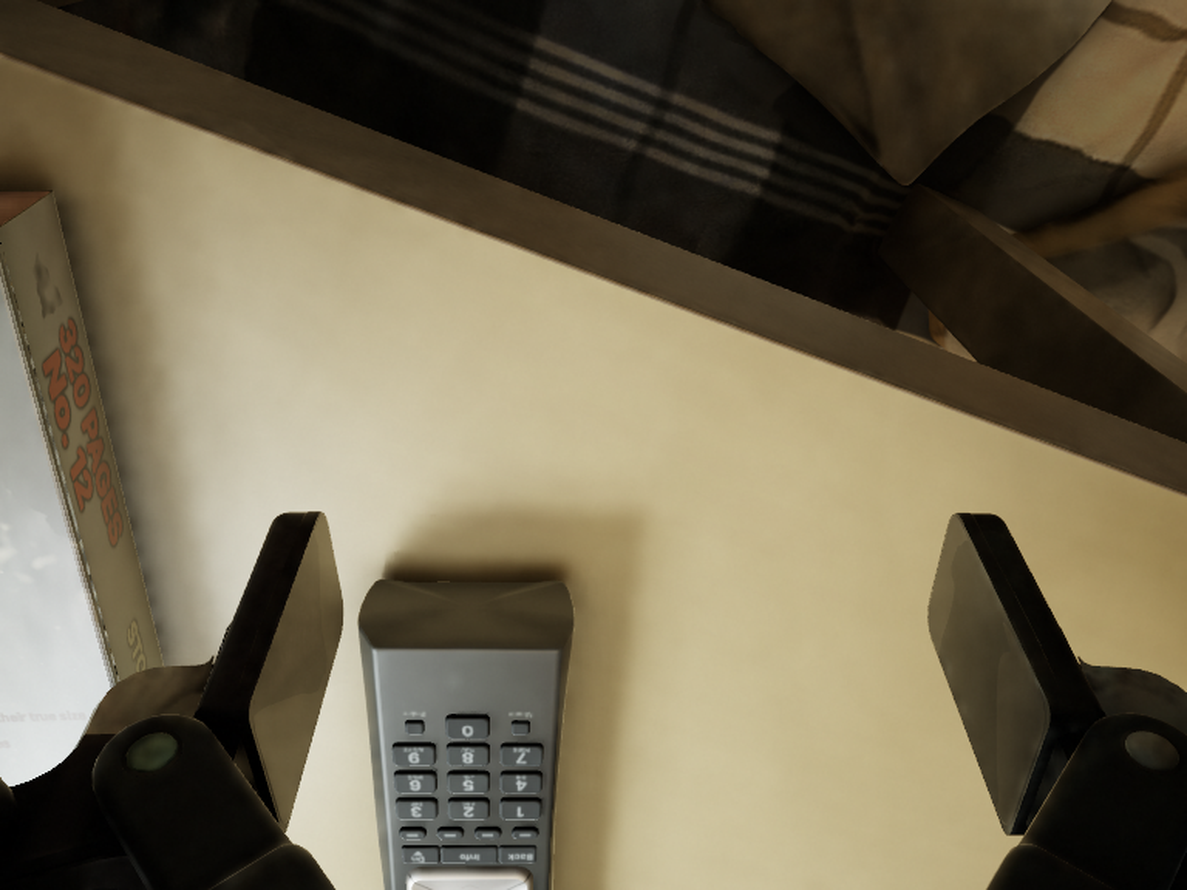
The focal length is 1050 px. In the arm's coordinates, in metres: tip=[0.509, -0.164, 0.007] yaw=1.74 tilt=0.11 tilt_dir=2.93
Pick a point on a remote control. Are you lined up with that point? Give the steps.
Remote control: at (487, 665)
Where the gripper would land: (604, 307)
Offset right in the image ≈ -0.029 m
Offset up in the image ≈ -0.079 m
Image right, in the arm's axes = (cos(yaw), sin(yaw)) = (cos(1.74), sin(1.74)) = (-0.168, 0.986)
Image up, in the arm's axes = (-sin(yaw), cos(yaw)) = (-0.986, -0.168)
Move = offset right × image right + offset up × image up = -0.029 × (-0.168, 0.986) + (-0.079) × (-0.986, -0.168) = (0.083, -0.015) m
New position = tip + move = (0.509, -0.164) + (0.083, -0.015) = (0.592, -0.179) m
Distance to move = √(0.083² + (-0.015)²) = 0.084 m
Lined up (within 0.02 m)? 0.084 ≥ 0.02, so no
